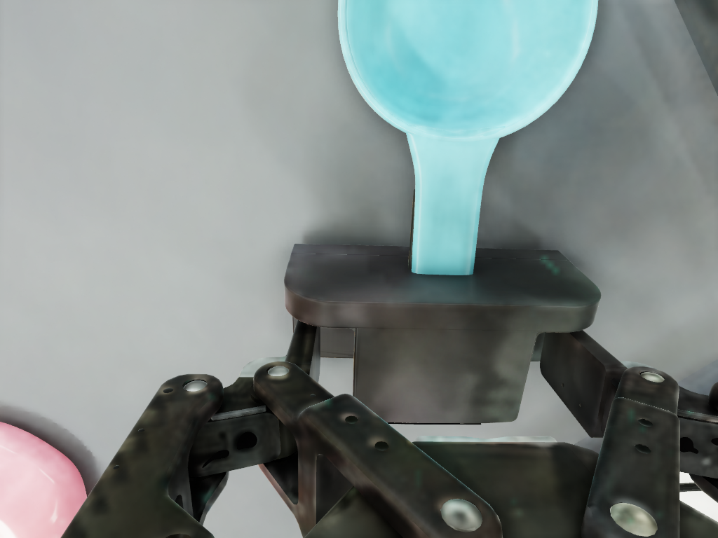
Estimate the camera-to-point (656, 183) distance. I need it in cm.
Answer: around 17.0 centimeters
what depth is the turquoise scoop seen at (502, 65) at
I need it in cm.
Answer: around 15.2 centimeters
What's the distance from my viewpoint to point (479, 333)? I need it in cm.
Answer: around 13.5 centimeters
